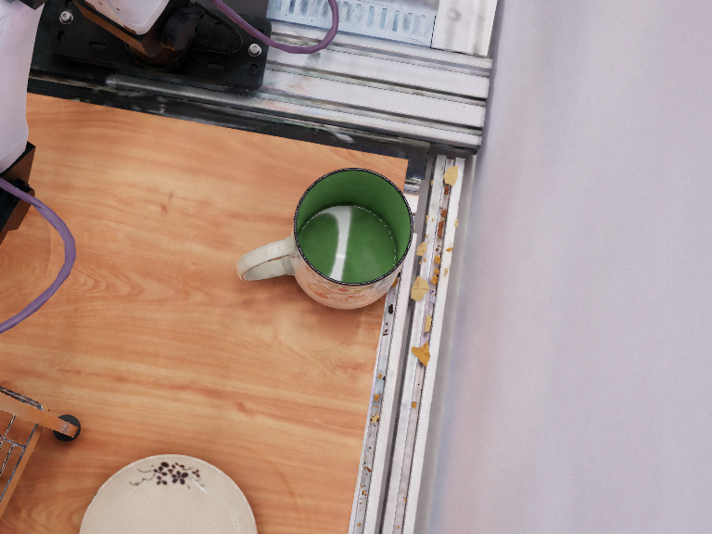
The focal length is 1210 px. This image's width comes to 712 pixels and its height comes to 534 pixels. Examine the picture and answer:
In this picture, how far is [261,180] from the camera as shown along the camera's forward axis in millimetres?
1131

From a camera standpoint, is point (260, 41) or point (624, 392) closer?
point (624, 392)

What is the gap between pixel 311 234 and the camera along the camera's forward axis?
1113 mm

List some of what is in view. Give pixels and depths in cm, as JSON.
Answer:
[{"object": "container", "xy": [332, 256], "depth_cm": 110.9}, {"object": "silver metal dish rack", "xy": [59, 425], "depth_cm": 98.5}]

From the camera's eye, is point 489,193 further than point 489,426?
Yes

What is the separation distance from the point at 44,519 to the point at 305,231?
342 mm

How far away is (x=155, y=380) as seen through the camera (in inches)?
42.65

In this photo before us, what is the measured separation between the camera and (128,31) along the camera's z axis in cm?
98.2

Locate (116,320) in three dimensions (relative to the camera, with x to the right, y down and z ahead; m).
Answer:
(-0.216, 0.048, 1.092)

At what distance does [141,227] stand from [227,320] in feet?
0.38

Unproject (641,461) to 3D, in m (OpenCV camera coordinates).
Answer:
(0.120, 0.082, 0.510)

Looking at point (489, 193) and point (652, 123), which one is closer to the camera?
point (652, 123)

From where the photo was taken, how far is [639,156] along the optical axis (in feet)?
1.95

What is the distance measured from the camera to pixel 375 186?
1.06m

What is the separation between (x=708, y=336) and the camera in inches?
17.74

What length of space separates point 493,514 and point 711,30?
0.42 meters

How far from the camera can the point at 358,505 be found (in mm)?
1097

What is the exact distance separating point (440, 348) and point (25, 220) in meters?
0.41
